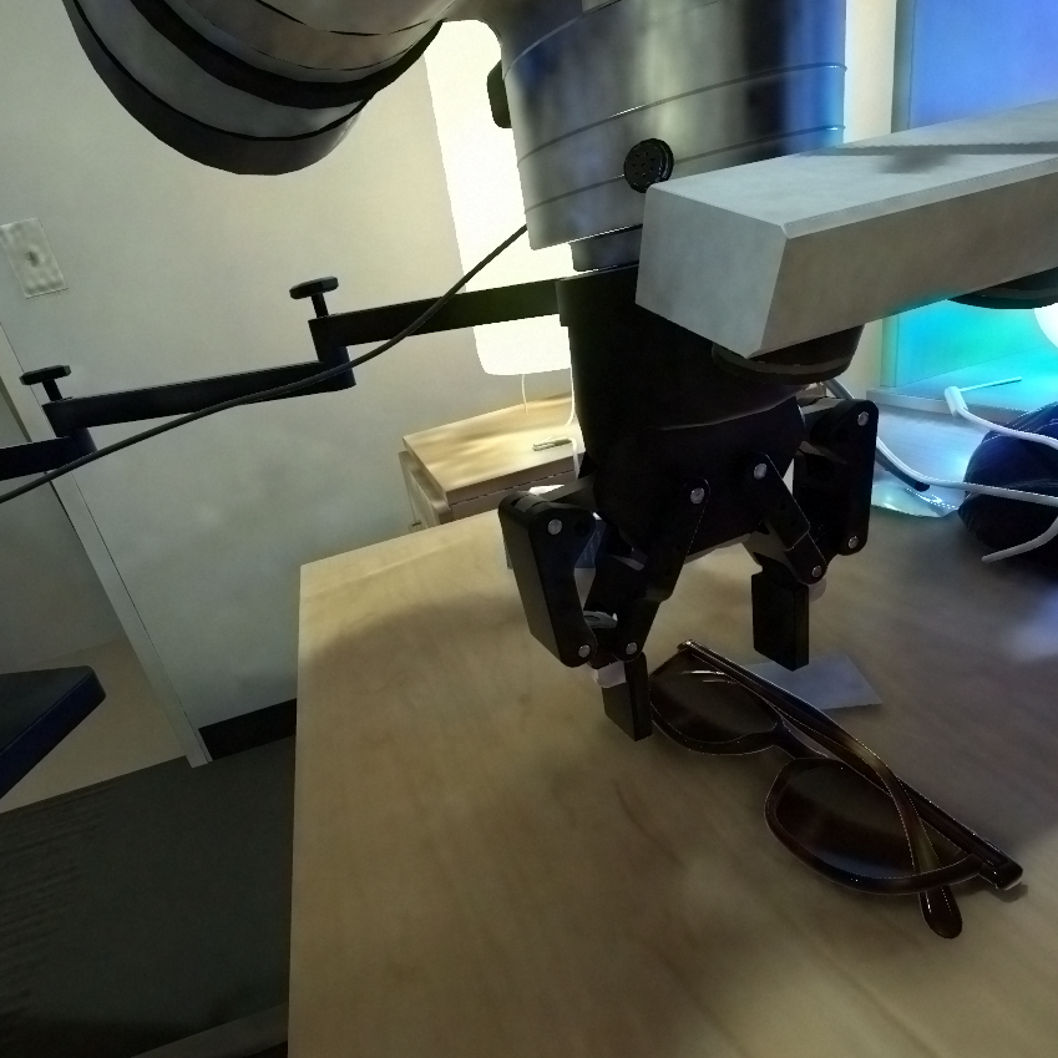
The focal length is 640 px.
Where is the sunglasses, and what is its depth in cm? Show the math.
Position in the image: (810, 800)
Edge pixels: (782, 845), (861, 743)
Size in the image = sqrt((861 - 782)^2 + (845 - 743)^2) = 129 px
Real size ≈ 4.4 cm
Depth = focal length * real size / size in the image = 640 * 4.4 / 129 = 21.8 cm
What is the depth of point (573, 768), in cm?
26.2
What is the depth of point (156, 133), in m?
0.212
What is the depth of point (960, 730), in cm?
23.5
